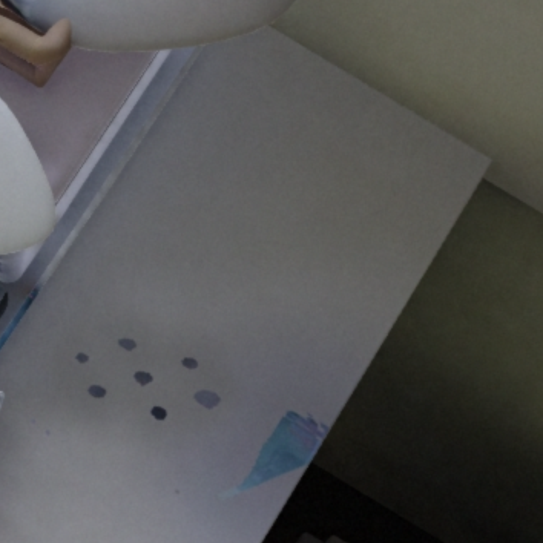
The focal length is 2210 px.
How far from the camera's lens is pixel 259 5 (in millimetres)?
973

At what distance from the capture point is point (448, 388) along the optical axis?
1.494 meters

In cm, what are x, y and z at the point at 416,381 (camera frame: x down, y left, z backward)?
(7.5, -9.9, -151.6)

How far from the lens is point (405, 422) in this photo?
5.273 ft

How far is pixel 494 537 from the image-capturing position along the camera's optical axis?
1.736m

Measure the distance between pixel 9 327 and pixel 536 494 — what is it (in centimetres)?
66.6

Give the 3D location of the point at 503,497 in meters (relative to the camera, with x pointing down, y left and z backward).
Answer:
(0.168, -0.172, -1.635)

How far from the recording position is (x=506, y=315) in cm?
132.4

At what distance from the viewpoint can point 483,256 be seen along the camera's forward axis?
4.158ft

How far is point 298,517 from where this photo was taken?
1819 millimetres

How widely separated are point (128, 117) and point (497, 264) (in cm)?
25.9

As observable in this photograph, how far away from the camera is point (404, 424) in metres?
1.612

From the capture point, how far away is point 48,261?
3.587 feet

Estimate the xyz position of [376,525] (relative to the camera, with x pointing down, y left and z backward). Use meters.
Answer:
(0.210, -0.087, -1.825)
